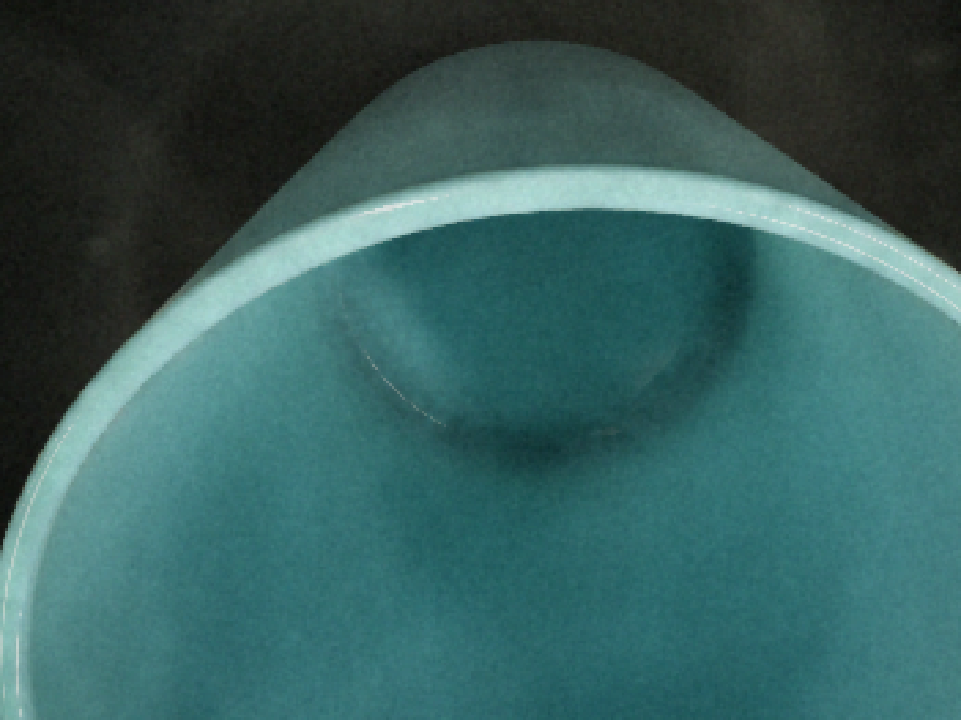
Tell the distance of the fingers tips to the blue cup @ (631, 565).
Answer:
around 46 mm
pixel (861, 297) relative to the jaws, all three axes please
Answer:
29 mm right, 19 mm up, 21 mm forward
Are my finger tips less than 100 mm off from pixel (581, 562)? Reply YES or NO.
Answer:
YES
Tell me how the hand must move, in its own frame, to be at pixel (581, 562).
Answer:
4 mm right, 21 mm down, 42 mm forward
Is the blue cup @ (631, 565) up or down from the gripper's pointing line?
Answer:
down
